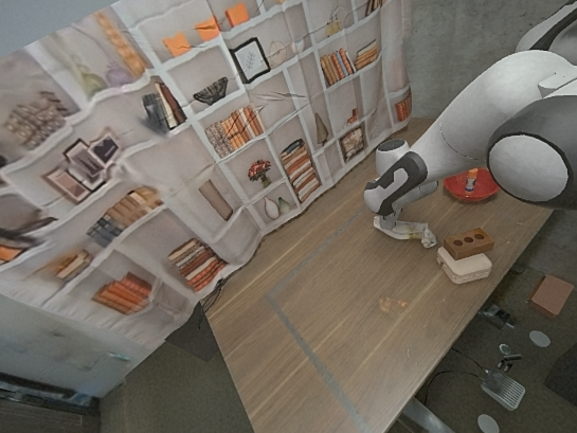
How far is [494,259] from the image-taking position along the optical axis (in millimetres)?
689

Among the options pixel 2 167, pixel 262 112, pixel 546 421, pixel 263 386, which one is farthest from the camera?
pixel 546 421

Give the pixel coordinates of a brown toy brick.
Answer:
(469, 239)

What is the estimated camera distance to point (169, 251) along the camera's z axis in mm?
808

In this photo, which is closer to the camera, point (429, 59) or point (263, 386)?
point (263, 386)

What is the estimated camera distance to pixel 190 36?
0.593m

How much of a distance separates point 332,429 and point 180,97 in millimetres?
915

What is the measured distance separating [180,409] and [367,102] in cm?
207.3

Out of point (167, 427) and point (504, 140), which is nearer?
point (504, 140)

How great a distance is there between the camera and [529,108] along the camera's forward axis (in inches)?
8.33

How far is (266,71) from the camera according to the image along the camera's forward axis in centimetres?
74.4

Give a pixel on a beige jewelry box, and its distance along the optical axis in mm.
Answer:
[455, 269], 657 mm

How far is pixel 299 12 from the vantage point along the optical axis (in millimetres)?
723

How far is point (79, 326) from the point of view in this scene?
58.79 inches

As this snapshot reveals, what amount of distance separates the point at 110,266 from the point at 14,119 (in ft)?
1.355

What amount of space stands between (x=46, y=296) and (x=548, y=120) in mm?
1010

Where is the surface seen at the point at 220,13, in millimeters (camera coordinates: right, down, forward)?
(-185, -552, 608)

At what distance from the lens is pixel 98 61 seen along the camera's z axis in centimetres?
51.3

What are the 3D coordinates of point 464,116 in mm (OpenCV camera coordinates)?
(235, -135, 314)
